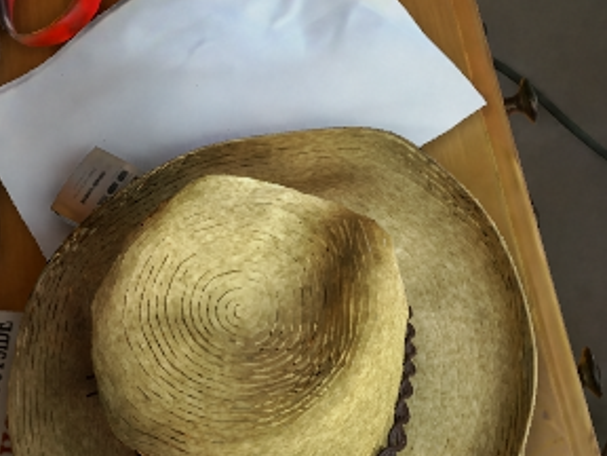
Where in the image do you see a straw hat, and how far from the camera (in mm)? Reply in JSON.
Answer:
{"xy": [300, 286], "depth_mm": 780}

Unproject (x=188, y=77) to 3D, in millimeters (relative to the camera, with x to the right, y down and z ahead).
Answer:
(-73, -96, 988)

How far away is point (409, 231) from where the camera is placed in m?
0.89

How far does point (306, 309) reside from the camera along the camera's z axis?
77.4 centimetres

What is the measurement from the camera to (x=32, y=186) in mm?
980

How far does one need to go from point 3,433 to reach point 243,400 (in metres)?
0.20

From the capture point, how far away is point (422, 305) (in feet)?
2.84

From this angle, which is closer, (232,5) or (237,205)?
(237,205)

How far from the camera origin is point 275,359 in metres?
0.76

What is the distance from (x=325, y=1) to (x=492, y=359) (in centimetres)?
27.7

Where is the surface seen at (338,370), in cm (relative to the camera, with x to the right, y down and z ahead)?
(1.7, 6.8, 73.7)

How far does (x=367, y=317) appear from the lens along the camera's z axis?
29.30 inches

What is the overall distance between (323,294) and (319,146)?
17.4 cm

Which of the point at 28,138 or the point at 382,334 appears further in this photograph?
the point at 28,138

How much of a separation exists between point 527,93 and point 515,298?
23.5cm

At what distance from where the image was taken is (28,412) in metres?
0.87

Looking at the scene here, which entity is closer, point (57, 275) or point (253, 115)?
point (57, 275)

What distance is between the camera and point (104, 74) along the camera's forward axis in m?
1.01
